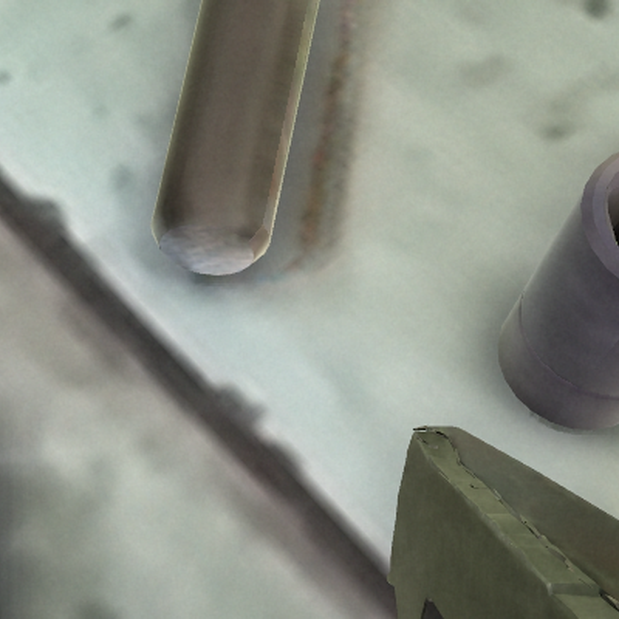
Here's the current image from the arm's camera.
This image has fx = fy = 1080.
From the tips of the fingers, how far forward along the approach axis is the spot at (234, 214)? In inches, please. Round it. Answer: The fingertips would come level with the spot at (234, 214) after a forward move of 2 in.
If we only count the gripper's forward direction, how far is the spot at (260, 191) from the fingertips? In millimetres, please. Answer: Moving straight along its axis, the tool tip reaches the level of the spot at (260, 191) after 53 mm.
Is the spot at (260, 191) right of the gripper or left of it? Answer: To line up with the spot at (260, 191), the gripper must shift right.
